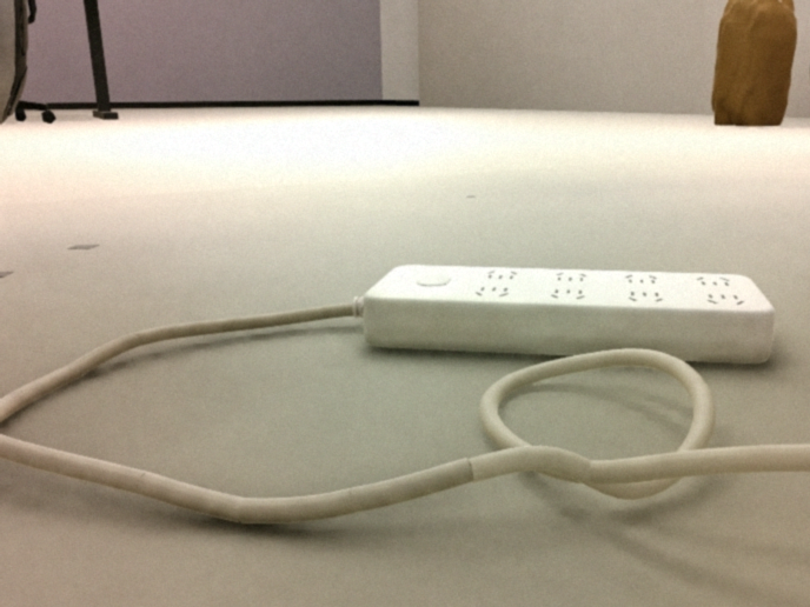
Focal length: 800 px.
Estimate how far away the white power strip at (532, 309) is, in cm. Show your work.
Real size ≈ 22.3 cm
Endpoints: (353, 301), (774, 320)
Size in pixels = √((774 − 353)² + (320 − 301)²) = 421 px
Distance from the camera = focal length × real size ÷ size in pixels = 800 × 22.3 ÷ 421 = 42.4 cm
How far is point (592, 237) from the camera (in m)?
0.787
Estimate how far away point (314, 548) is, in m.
0.252
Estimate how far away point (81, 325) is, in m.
0.494
